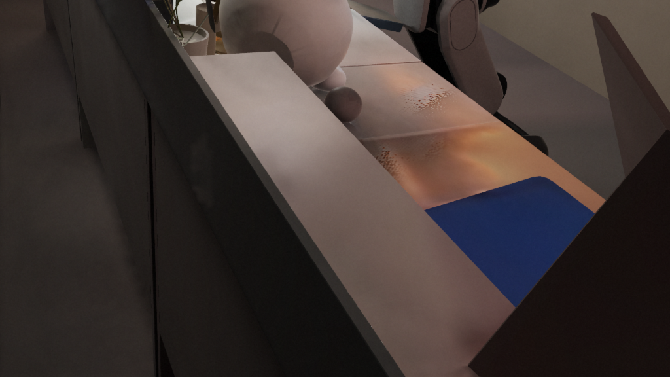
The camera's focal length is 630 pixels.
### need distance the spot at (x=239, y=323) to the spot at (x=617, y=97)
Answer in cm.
Roughly 56 cm

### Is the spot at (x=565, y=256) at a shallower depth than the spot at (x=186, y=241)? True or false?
True

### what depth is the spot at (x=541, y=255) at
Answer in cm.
Roughly 83 cm

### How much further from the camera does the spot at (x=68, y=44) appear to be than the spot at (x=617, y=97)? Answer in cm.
Roughly 190 cm

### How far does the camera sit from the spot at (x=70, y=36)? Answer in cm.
Roughly 221 cm

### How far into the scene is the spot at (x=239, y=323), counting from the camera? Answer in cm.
Roughly 81 cm

